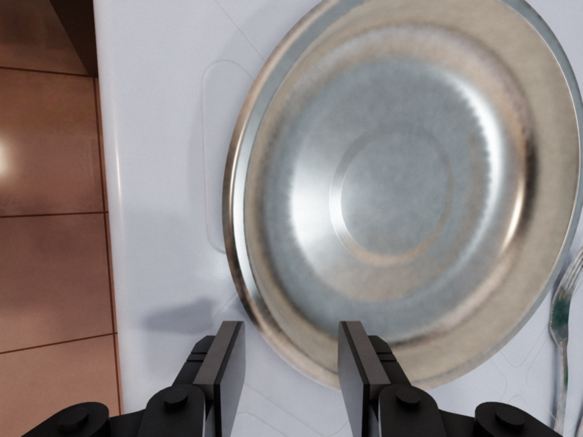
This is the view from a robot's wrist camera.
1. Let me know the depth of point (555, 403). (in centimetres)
25.8 cm
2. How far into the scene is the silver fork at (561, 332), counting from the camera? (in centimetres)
24.4 cm
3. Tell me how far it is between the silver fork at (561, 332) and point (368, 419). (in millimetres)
239 mm
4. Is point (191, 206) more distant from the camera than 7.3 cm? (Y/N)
Y
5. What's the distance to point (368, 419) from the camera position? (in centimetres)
8.3 cm
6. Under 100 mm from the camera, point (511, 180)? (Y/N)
N
